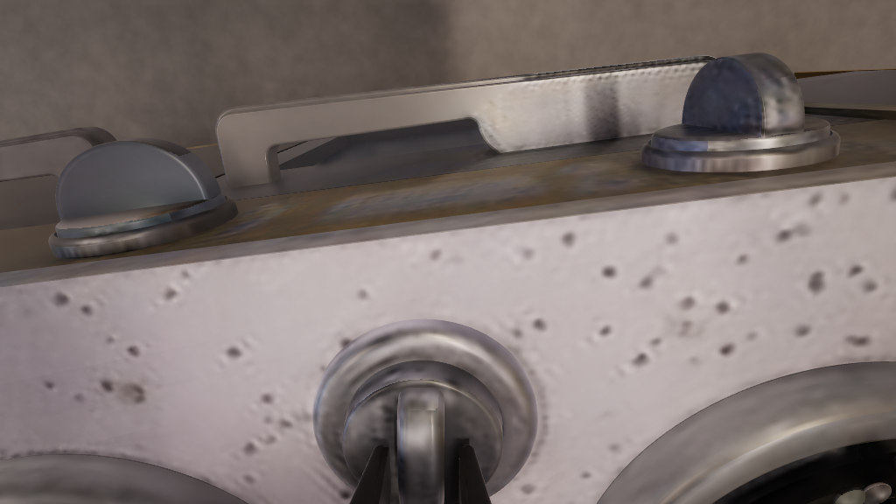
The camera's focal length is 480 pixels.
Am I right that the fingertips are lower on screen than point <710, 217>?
yes
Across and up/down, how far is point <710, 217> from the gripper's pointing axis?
right: 6.1cm; up: 5.2cm
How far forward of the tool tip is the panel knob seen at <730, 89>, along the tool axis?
approximately 6.9cm
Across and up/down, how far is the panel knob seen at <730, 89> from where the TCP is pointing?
right: 9.0cm; up: 7.7cm
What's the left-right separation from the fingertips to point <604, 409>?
right: 4.3cm
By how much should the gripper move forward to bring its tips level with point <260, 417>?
approximately 1.5cm
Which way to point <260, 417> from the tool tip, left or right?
left
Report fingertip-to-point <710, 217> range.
approximately 8.1cm
